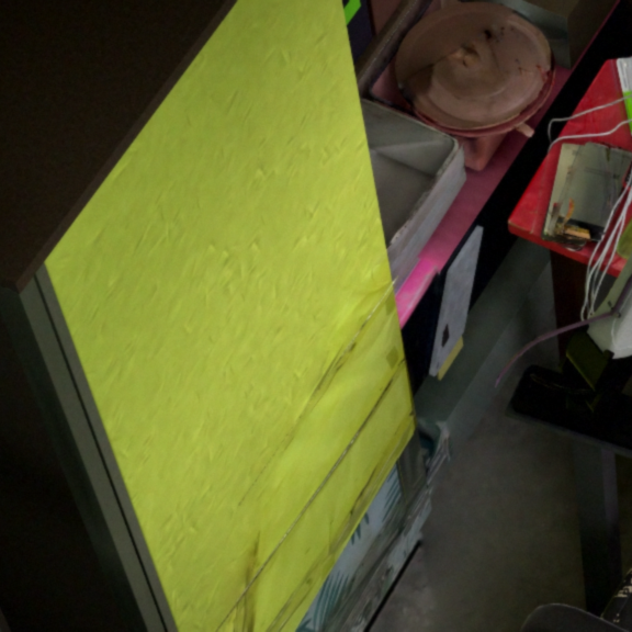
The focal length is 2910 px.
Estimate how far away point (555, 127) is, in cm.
433.1
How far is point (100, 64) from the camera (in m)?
3.028
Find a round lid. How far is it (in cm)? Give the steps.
Position in the image: (505, 64)
Edge pixels: (395, 64), (550, 64)
Size in the image = 550 - 395 = 155 px
True size ≈ 22.4 cm
Distance from the camera = focal length · true size / size in the image = 2910 · 22.4 / 155 = 420.5 cm
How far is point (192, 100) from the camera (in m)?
3.106
